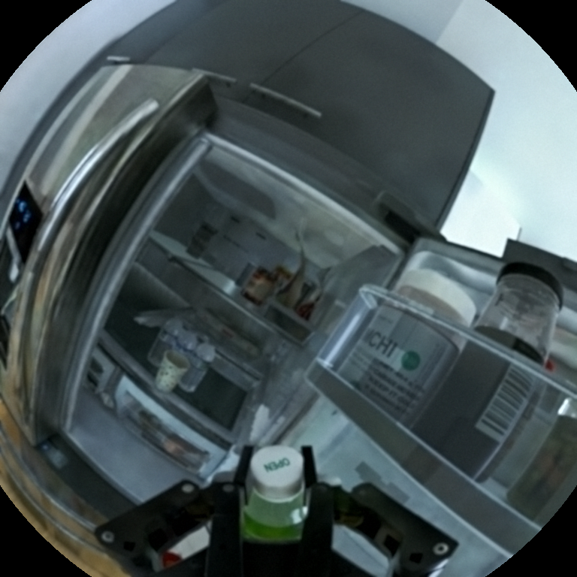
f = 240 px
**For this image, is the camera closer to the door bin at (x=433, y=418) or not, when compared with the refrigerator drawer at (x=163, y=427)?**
yes

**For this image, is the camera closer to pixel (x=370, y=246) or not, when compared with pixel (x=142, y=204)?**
no

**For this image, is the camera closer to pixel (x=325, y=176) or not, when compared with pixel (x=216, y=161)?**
yes

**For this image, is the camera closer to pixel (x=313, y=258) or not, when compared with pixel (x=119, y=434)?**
no

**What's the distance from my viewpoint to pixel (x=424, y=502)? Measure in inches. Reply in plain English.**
Looks like 7.4 inches.

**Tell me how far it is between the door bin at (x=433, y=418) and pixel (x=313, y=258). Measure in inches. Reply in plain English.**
About 34.0 inches apart.

